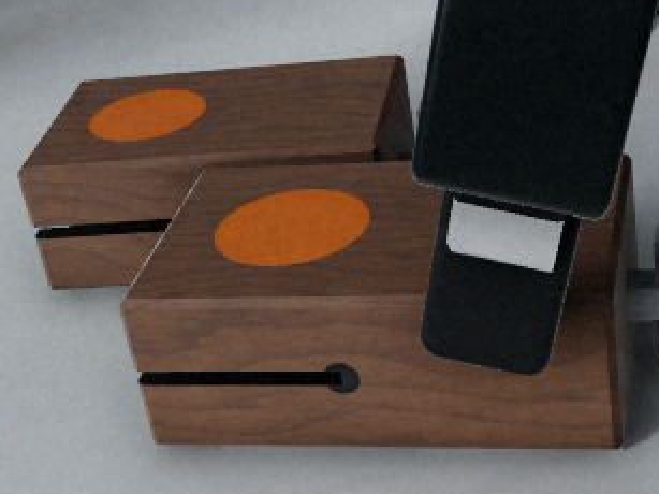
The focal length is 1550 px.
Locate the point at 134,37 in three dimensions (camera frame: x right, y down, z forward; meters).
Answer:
(-0.064, -0.069, 0.512)

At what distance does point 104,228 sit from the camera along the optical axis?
0.359 meters

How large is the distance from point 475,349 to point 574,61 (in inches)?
2.76

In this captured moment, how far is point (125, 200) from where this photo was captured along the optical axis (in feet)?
1.153

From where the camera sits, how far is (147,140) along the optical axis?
1.165 ft

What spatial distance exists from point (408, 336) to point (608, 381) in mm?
36

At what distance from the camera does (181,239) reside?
0.307 m

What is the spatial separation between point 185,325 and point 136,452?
1.34 inches

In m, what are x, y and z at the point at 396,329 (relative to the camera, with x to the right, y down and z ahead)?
(0.012, 0.015, 0.277)

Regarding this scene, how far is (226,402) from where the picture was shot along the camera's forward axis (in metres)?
0.295

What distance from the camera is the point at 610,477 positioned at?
27.6 centimetres

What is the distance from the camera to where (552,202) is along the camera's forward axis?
0.205 m

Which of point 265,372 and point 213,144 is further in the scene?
point 213,144

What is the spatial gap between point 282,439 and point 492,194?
0.104m

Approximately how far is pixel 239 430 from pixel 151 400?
1.8 centimetres

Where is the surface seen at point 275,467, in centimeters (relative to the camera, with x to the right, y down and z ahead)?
(-1.0, 4.2, 29.4)

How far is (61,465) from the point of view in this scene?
306 mm

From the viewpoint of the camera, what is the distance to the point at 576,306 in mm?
266

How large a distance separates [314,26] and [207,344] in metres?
0.225
